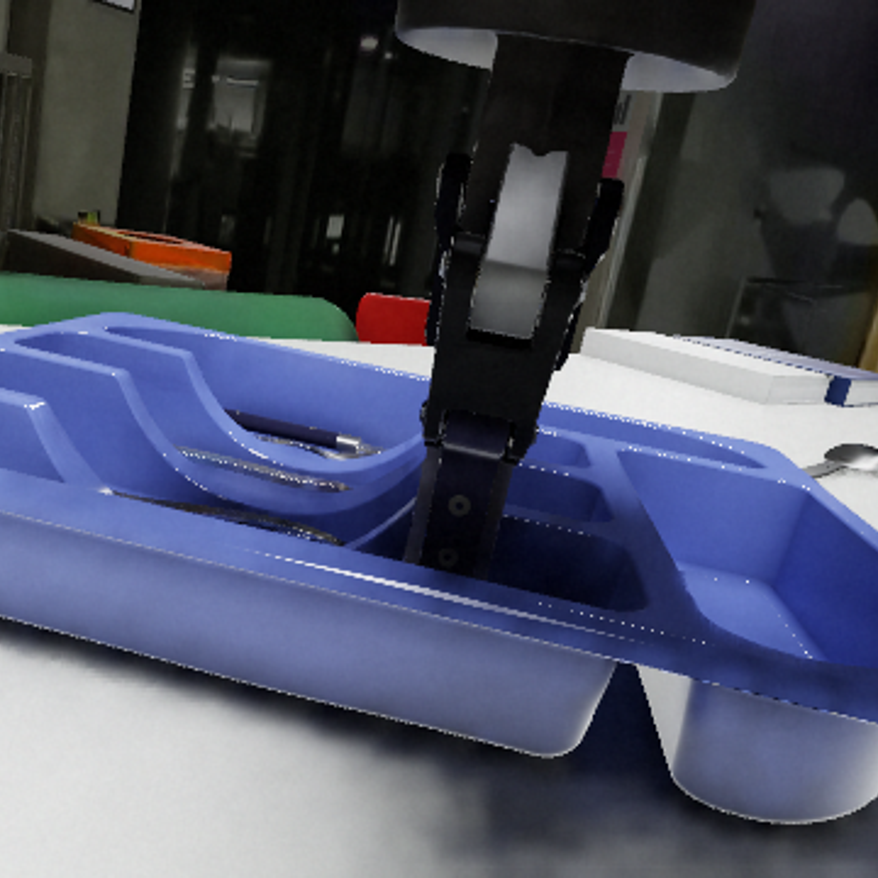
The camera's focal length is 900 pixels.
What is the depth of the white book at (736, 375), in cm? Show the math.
True size ≈ 28.1 cm
Edges: (583, 338), (823, 396)
Size in the image = √((823 − 583)² + (396 − 338)²) = 247 px
Distance = focal length × true size / size in the image = 900 × 28.1 / 247 = 102.4 cm
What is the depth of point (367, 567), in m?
0.20
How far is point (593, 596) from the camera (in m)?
0.25
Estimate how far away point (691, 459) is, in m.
0.37
